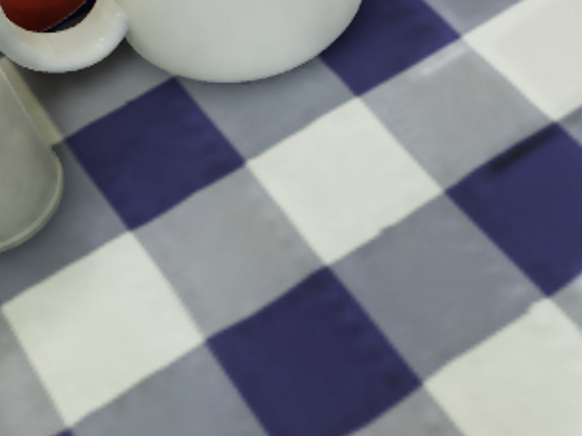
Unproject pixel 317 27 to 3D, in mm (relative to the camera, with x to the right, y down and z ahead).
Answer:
(8, -58, 325)

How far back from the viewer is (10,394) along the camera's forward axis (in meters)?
0.286

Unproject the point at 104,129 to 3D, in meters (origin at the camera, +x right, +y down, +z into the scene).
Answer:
(-0.057, -0.027, 0.333)

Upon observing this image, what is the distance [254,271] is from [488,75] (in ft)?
0.314

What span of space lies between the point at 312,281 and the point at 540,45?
0.107 m

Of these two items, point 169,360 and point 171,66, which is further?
point 171,66

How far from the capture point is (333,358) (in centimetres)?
28.1

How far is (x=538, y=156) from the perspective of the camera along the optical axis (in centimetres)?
30.8

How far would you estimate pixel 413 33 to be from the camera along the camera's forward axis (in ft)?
1.113

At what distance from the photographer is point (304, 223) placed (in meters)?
0.305

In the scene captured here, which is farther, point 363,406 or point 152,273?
point 152,273

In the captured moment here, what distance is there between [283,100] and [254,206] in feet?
0.129

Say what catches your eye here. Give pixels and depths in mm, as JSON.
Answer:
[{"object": "white mug", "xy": [198, 2], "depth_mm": 304}]

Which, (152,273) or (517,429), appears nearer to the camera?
(517,429)

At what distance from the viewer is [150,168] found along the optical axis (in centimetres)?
32.2

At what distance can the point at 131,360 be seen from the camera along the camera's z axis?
0.287 metres

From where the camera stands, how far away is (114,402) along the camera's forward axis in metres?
0.281
